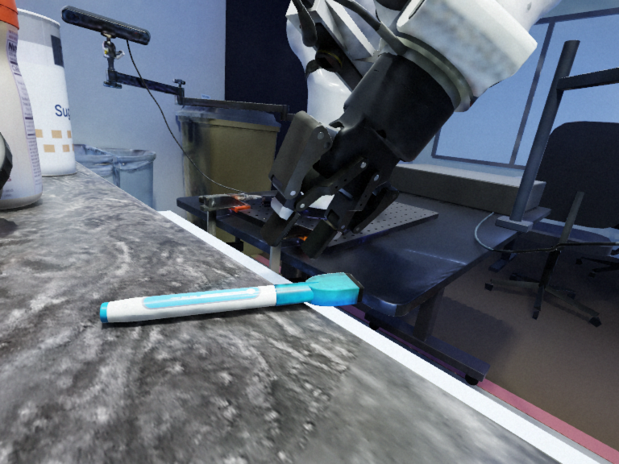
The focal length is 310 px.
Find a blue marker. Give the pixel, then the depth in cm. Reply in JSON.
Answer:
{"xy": [184, 307], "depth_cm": 13.7}

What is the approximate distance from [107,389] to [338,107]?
1.811 ft

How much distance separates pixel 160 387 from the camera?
0.341ft

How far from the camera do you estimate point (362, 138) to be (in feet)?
0.788

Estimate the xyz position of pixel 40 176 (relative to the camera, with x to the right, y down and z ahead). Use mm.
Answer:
(-239, -50, 279)

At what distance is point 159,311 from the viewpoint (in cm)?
13.4

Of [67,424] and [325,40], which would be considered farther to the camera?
[325,40]

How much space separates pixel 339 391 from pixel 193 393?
0.049m

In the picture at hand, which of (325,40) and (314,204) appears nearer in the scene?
(325,40)

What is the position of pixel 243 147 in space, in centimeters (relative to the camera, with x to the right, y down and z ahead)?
(-44.0, -55.8, 207.7)

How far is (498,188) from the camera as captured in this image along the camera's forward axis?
92.9 centimetres

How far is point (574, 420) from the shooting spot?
120.6cm

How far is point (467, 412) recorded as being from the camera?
0.107m

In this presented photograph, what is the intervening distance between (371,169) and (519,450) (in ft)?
0.681

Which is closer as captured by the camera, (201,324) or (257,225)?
(201,324)

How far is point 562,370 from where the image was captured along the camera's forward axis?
1485 mm

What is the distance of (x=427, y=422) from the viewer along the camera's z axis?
0.101 metres

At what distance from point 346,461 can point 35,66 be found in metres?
0.492
